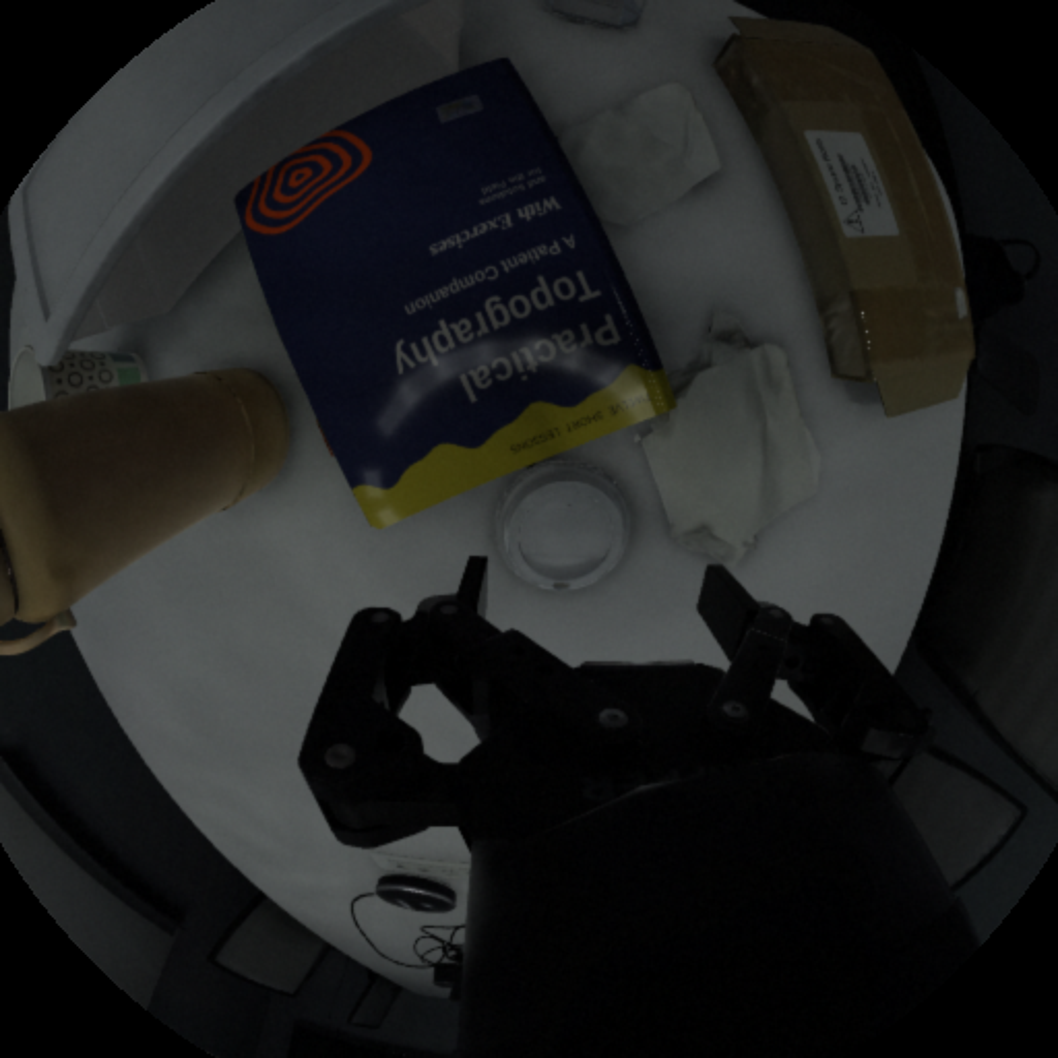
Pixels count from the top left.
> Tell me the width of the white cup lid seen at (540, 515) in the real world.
3.5 inches
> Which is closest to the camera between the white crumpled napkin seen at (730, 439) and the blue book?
the blue book
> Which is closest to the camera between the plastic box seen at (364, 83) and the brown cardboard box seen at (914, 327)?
the plastic box
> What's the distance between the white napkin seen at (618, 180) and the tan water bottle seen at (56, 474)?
12.6 inches
